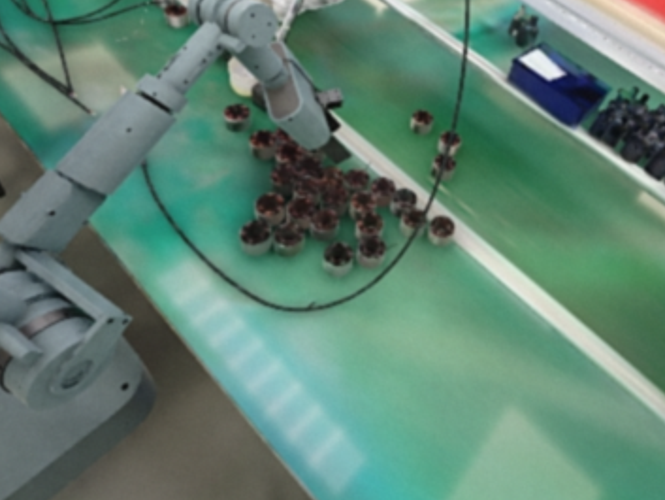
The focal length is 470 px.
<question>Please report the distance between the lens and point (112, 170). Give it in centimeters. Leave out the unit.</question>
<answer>54.5</answer>
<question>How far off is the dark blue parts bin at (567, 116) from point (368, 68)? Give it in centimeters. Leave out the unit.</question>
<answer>49.3</answer>
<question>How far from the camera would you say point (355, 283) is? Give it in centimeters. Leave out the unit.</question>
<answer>81.6</answer>
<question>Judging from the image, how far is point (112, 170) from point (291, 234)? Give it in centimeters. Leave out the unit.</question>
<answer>33.8</answer>
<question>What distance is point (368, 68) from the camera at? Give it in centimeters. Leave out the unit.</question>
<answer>108.1</answer>
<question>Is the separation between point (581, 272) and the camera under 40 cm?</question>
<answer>No</answer>
